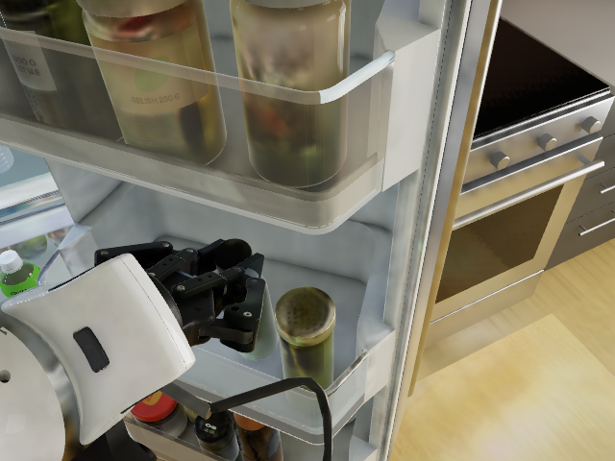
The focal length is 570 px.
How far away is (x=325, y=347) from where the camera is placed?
478 mm

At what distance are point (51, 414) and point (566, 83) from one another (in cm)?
153.1

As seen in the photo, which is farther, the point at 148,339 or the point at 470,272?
the point at 470,272

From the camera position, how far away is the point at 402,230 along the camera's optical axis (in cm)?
42.4

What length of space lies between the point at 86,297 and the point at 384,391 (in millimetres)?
416

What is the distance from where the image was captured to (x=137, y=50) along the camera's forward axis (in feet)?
0.992

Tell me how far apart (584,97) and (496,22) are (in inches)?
44.65

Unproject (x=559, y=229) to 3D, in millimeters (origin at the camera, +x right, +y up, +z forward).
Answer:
(796, 5, 1792)

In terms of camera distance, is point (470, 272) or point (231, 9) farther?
point (470, 272)

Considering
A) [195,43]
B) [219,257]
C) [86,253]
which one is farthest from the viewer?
[86,253]

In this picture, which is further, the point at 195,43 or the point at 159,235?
the point at 159,235

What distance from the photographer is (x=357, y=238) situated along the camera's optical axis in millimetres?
625

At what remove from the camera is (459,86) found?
367 millimetres

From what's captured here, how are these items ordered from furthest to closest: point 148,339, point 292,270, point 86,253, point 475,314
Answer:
1. point 475,314
2. point 292,270
3. point 86,253
4. point 148,339

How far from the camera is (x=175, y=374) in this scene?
258 mm

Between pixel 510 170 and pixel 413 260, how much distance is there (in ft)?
3.607

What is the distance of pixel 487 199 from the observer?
1470 mm

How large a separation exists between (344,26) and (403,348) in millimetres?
343

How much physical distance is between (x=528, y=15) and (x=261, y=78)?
66.67 inches

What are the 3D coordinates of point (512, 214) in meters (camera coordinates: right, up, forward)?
(0.572, 0.044, 1.584)

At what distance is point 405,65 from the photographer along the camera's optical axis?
30.2 centimetres

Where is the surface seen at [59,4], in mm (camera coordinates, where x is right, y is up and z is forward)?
(-138, 126, 316)

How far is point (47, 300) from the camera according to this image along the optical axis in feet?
0.860
